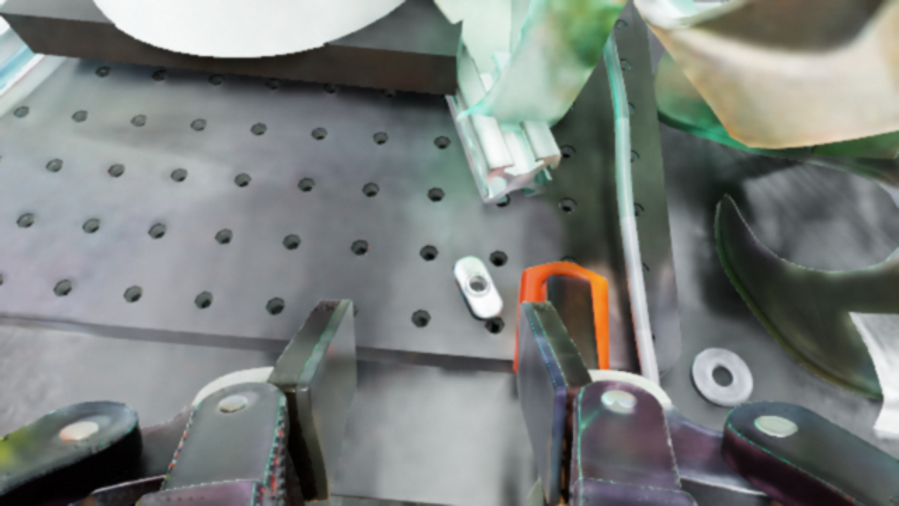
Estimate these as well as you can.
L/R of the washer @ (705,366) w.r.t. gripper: right
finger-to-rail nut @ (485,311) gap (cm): 6.3
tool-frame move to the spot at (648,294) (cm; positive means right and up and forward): 7.3, -1.4, 6.6
